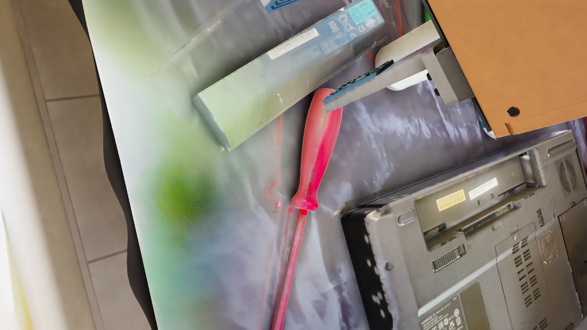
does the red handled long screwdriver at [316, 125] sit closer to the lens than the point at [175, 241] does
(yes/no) no
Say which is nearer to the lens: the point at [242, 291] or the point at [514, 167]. the point at [242, 291]
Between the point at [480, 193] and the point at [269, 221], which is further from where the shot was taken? the point at [480, 193]
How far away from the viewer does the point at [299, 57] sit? 11.1 inches
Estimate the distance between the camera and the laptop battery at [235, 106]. 9.8 inches
